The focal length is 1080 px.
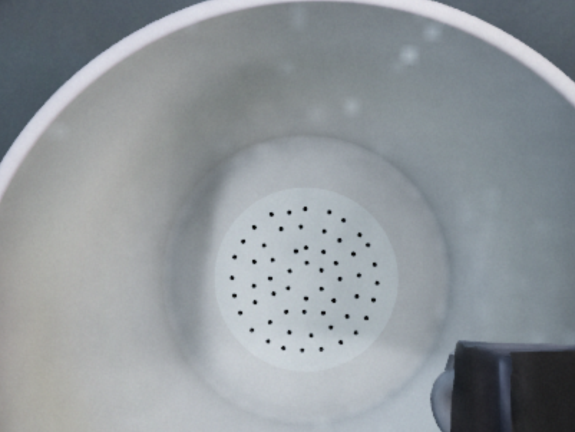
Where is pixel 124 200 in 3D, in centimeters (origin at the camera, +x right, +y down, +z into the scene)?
(-3.9, -0.4, 25.8)

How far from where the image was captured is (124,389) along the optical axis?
25.8 cm

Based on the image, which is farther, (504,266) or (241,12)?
(504,266)

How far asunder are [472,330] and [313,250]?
45 mm

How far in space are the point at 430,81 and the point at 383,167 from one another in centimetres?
5.5

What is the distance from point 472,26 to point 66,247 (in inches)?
4.12

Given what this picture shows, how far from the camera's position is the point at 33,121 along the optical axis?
6.99 inches

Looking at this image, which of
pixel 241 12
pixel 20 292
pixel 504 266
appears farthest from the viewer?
pixel 504 266

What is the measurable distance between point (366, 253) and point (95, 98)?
0.369 feet

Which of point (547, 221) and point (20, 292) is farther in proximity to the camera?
point (547, 221)

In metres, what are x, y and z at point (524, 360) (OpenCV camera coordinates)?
(0.020, 0.012, 0.094)

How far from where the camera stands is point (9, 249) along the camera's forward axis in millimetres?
196

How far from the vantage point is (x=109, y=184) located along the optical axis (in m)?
0.246

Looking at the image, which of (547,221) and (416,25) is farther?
(547,221)

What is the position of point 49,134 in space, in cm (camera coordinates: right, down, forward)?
(-4.0, -1.4, 18.3)

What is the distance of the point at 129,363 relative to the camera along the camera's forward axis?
0.265 metres

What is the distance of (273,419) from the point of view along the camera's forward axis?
28.5cm

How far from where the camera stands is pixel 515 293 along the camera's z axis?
259 mm

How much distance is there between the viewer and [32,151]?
7.11 inches

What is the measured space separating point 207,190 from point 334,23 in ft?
0.305

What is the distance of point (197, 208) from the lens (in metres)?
0.282

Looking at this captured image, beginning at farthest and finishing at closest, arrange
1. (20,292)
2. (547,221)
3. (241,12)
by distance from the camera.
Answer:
(547,221)
(20,292)
(241,12)

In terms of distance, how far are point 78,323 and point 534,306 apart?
0.104m
